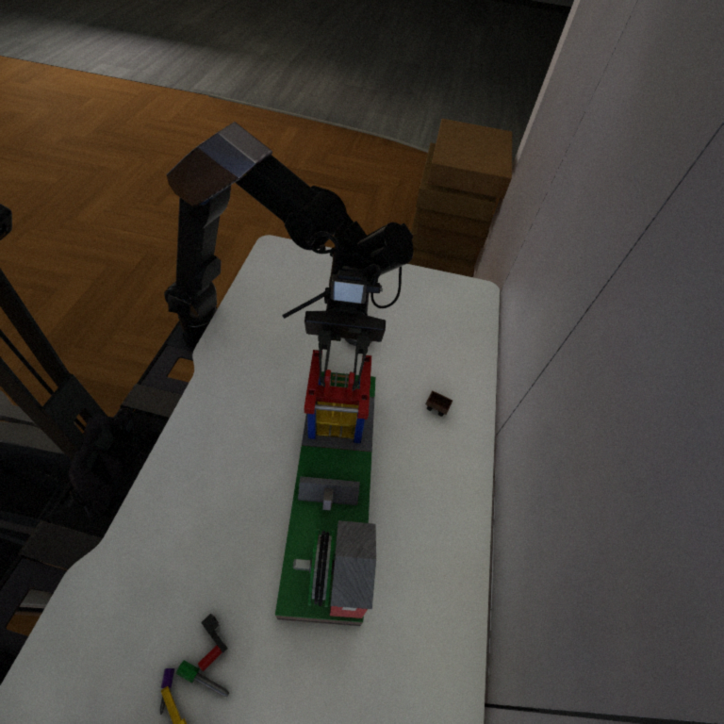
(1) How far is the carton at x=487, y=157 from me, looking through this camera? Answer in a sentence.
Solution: The carton at x=487, y=157 sits 169.4 cm from the camera.
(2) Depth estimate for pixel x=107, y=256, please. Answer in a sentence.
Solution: Along the camera's viewing axis, pixel x=107, y=256 is 206.3 cm out.
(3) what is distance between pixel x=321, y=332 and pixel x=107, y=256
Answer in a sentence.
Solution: Pixel x=107, y=256 lies at a distance from pixel x=321, y=332 of about 191.0 cm.
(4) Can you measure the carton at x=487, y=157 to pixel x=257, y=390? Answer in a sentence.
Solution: Taking depth into account, the carton at x=487, y=157 and pixel x=257, y=390 are 138.3 cm apart.
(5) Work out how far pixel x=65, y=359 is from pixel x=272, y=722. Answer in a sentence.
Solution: In the real scene, pixel x=65, y=359 and pixel x=272, y=722 are separated by 162.7 cm, point to point.
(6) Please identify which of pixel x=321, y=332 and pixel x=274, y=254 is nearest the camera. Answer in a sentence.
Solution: Of pixel x=321, y=332 and pixel x=274, y=254, the camera is closer to pixel x=321, y=332.
